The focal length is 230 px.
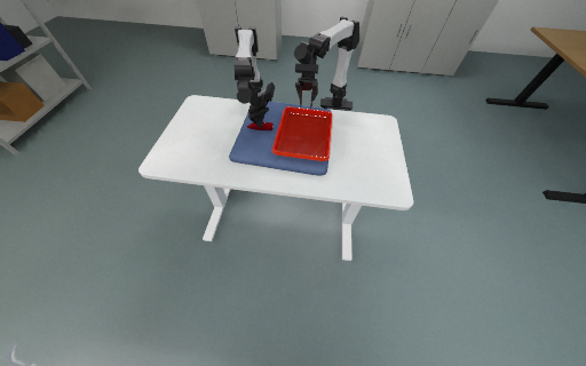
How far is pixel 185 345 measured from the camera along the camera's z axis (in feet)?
4.11

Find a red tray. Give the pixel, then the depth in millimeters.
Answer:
(290, 138), 1106 millimeters

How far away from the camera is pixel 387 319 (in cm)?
135.2

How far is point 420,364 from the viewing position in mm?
1234

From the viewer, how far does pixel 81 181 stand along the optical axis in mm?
1866

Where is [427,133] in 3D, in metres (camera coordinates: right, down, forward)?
(1.354, -0.501, 2.323)

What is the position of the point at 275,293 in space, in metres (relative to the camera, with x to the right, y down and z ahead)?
(-0.109, 0.679, 1.418)

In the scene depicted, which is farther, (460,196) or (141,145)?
(141,145)

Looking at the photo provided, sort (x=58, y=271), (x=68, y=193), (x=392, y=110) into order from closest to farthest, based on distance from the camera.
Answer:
(x=58, y=271) → (x=68, y=193) → (x=392, y=110)

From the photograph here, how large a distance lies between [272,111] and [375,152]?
571mm

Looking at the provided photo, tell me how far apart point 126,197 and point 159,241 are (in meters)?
0.52

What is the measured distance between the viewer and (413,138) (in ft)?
7.44

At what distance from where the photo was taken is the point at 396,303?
140.3 centimetres

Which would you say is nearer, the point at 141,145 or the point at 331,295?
the point at 331,295

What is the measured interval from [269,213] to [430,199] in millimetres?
1294

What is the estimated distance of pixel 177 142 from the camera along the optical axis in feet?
3.69

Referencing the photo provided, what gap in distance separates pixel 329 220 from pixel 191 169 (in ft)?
3.46

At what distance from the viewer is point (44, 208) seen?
1713 mm

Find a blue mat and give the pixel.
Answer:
(251, 149)
